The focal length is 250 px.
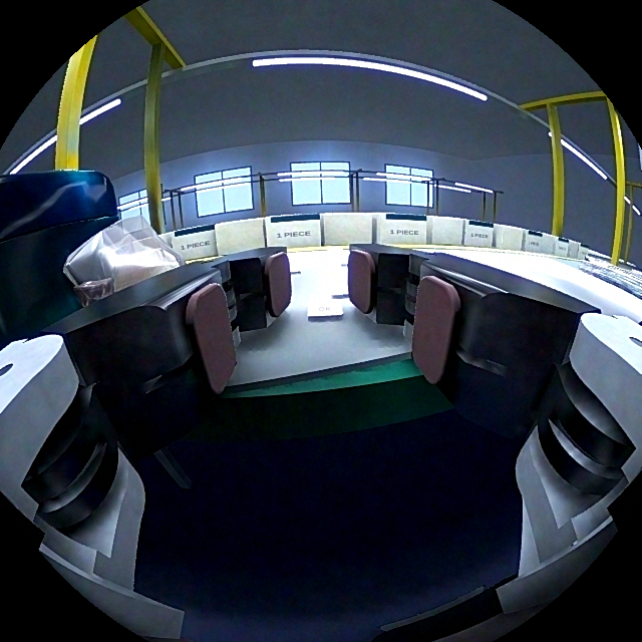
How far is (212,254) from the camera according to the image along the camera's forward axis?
45.4 centimetres

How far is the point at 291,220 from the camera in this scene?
427 mm

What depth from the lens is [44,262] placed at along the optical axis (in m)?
0.13

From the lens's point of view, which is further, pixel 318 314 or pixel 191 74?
pixel 191 74

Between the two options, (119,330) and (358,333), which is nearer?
(119,330)

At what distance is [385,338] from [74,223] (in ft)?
1.13

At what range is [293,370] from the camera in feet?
0.33

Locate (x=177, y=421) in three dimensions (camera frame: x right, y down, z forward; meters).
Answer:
(-0.036, 0.025, 0.052)

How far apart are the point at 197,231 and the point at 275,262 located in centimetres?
41.2

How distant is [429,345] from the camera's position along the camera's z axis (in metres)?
0.07

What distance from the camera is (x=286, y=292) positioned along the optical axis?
13.1cm

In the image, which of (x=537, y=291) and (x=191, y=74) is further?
(x=191, y=74)

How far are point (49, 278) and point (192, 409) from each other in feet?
0.83

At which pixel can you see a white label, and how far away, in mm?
(321, 307), 155 mm

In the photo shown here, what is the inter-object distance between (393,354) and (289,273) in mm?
70

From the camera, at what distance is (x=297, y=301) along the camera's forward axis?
0.17 m

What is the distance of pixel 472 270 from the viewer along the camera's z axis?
0.206 ft

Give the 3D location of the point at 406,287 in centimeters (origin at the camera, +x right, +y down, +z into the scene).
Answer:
(3.7, -1.4, 10.2)

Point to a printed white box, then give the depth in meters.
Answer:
(198, 247), 0.441 meters
